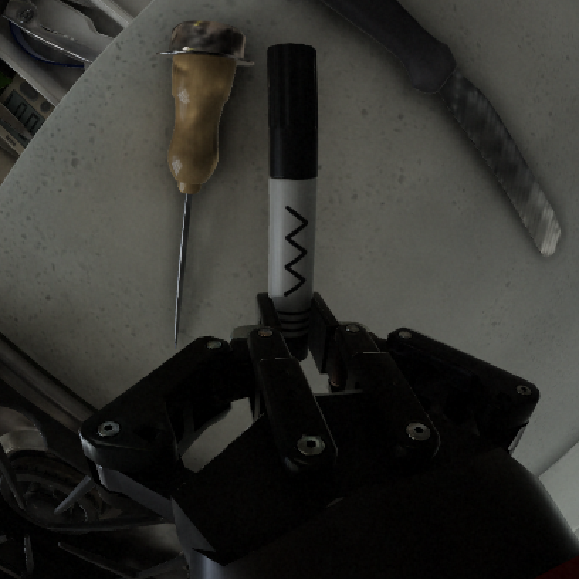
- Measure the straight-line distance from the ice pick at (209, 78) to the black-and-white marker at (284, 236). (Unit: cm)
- 8 cm.
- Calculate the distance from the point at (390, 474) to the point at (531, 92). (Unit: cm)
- 26 cm.
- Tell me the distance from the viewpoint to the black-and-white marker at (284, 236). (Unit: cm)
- 15 cm.
